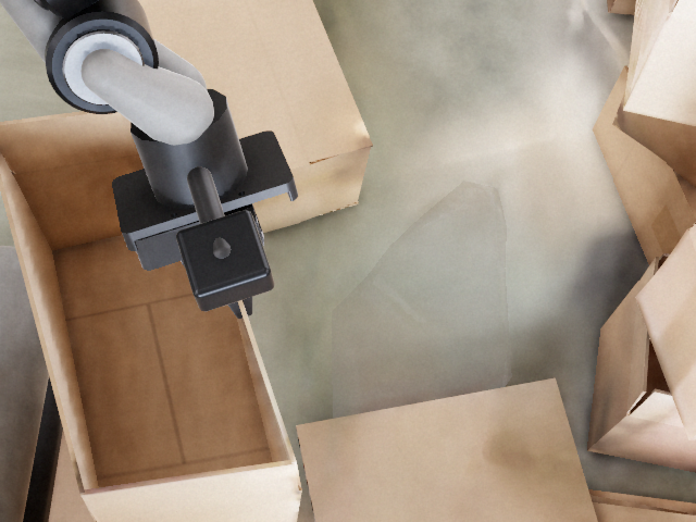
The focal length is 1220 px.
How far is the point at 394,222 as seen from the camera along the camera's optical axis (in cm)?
125.3

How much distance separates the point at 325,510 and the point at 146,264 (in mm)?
458

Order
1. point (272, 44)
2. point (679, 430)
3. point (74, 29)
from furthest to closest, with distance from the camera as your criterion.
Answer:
point (272, 44) → point (679, 430) → point (74, 29)

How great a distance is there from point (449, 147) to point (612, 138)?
169 millimetres

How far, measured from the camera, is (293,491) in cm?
76.0

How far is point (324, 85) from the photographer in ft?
3.808

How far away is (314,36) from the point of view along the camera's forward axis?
1.183 m

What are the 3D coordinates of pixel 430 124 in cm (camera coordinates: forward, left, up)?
(130.5, -8.8, 14.6)

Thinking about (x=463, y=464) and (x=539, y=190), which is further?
(x=539, y=190)

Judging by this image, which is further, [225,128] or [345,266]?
[345,266]

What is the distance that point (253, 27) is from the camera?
1180 mm

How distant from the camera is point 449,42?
1.350 m

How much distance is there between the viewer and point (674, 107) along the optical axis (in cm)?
100.9

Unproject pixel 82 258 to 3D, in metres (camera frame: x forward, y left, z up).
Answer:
(0.953, 0.207, 0.002)

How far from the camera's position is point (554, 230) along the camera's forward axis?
1266mm

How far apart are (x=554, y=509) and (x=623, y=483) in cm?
9.3

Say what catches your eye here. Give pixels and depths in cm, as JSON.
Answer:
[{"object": "cardboard", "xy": [688, 508], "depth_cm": 114.4}]

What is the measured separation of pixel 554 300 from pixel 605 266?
0.069 meters
